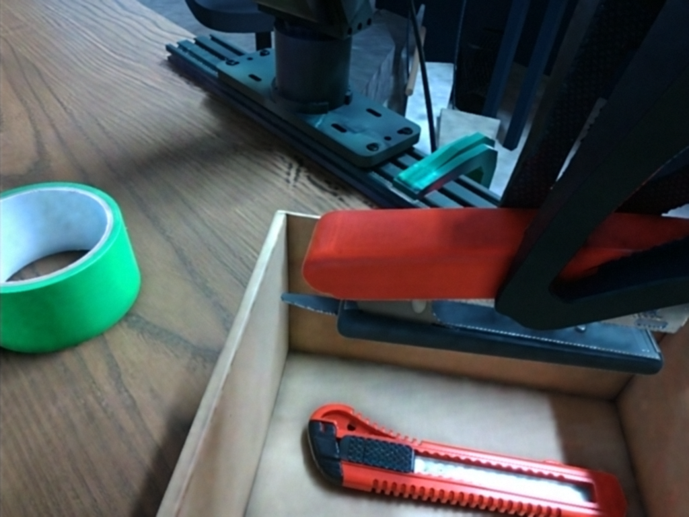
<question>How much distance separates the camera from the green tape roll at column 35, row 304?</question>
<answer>9.9 inches</answer>
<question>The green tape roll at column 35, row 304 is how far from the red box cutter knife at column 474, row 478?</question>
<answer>9.0 inches</answer>
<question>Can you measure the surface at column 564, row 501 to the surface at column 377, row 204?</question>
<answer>9.3 inches</answer>
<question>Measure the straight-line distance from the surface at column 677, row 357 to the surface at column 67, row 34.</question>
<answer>26.0 inches</answer>
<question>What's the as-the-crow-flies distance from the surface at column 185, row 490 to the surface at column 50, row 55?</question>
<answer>22.1 inches</answer>
